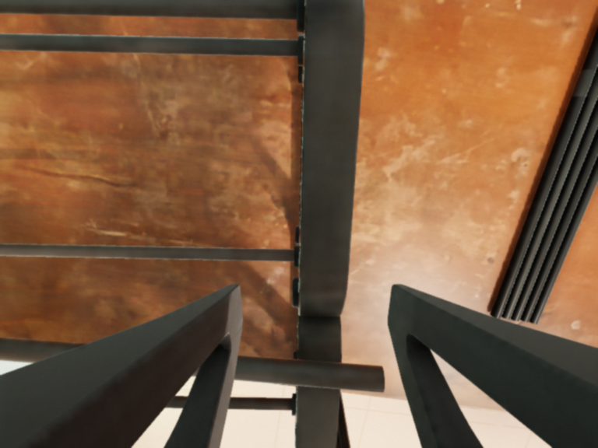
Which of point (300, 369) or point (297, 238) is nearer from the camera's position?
point (300, 369)

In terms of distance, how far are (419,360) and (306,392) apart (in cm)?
9.4

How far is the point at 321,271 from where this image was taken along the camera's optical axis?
0.129 meters

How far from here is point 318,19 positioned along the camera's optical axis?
0.346ft

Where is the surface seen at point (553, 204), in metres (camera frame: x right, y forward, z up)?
(0.272, 0.309, 0.020)

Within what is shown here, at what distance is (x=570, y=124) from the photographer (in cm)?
28.9

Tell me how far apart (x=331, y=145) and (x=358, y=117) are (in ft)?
0.048

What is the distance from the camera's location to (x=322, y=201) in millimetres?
121

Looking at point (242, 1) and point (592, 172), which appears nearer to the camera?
point (242, 1)

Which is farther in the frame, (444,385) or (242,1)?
(242,1)

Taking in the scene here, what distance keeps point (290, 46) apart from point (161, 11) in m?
0.082

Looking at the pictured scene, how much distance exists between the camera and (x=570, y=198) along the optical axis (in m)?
0.310

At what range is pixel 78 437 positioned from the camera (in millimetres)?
26

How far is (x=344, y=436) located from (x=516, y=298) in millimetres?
499

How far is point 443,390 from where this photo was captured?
0.217ft

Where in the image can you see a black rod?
[544,243]

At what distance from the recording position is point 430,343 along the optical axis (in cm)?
6.1

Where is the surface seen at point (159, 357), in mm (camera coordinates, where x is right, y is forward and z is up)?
(-19, 39, -18)
